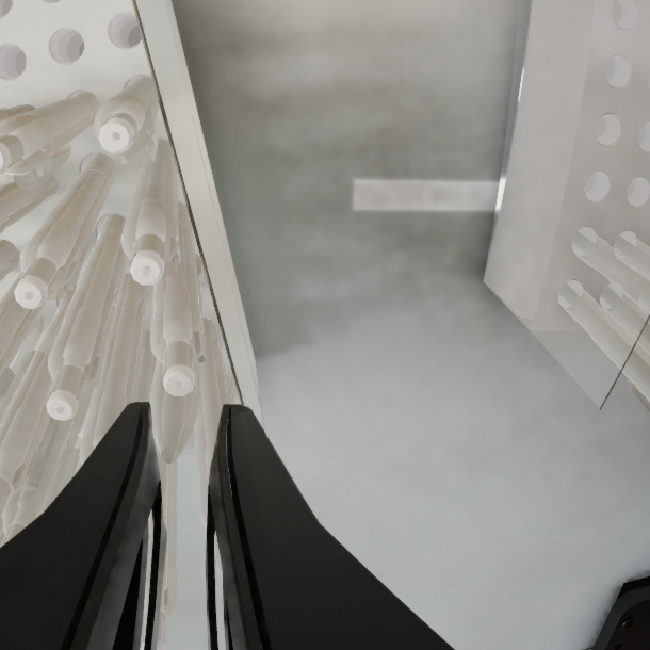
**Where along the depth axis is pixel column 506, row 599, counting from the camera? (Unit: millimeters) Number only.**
317

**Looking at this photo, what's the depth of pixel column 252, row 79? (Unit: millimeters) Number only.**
206

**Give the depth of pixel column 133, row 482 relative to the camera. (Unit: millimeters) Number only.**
71

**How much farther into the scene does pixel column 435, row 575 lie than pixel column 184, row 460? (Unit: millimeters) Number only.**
45

